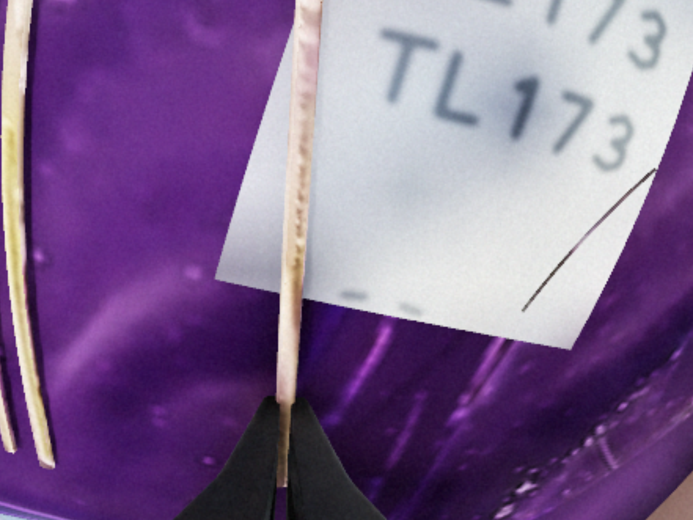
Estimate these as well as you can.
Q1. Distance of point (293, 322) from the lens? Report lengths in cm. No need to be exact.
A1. around 9 centimeters

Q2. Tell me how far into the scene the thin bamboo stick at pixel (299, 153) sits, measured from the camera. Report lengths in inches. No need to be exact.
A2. around 3 inches

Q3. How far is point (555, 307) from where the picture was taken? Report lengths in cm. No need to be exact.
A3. around 10 centimeters

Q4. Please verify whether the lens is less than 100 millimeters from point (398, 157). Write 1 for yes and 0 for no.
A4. 1

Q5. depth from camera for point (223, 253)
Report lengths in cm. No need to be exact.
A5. around 8 centimeters

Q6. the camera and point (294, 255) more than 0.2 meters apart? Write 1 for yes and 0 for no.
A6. 0

